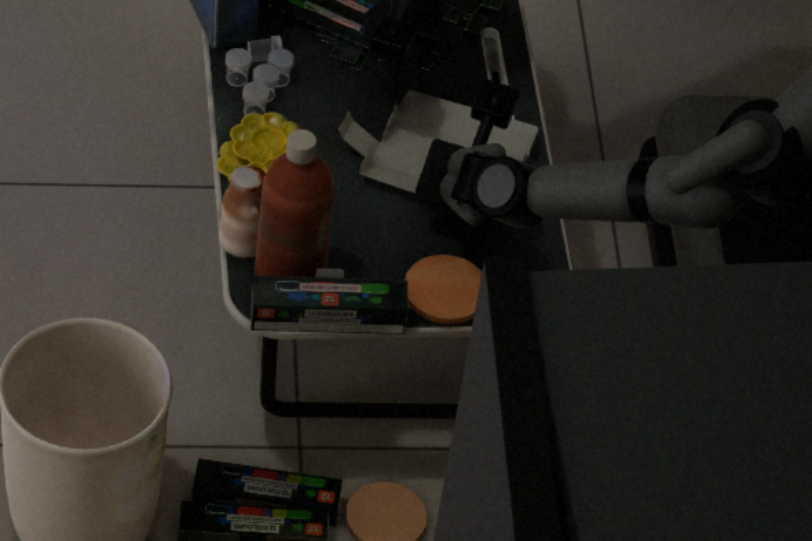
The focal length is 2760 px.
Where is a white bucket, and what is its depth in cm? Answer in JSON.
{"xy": [52, 382], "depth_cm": 297.2}
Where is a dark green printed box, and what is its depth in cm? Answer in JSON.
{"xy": [358, 296], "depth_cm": 286.7}
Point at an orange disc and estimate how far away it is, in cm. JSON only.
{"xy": [375, 519], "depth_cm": 303.4}
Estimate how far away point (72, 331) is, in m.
2.922
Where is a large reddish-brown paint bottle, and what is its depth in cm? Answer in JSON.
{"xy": [288, 230], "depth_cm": 283.4}
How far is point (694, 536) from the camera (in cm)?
233.3
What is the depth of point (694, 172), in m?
2.604
